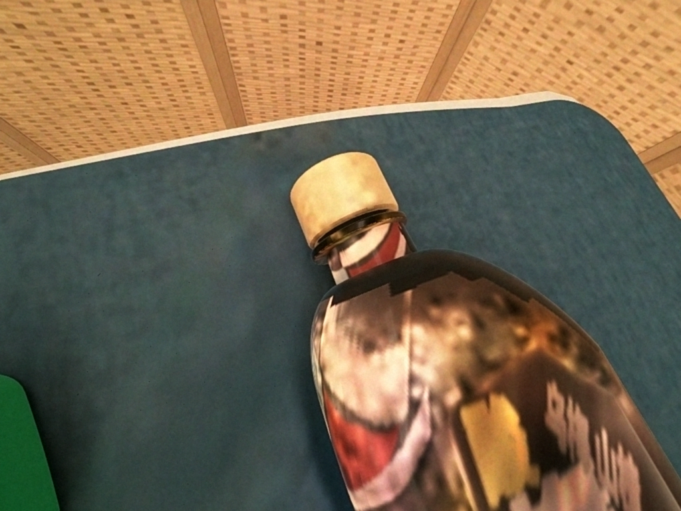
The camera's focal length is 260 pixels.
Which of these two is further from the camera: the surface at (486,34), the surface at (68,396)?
surface at (486,34)
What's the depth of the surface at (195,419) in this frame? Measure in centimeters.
8.7
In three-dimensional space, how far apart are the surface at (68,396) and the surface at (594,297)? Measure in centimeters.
22.0
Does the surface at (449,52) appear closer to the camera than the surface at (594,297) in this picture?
No
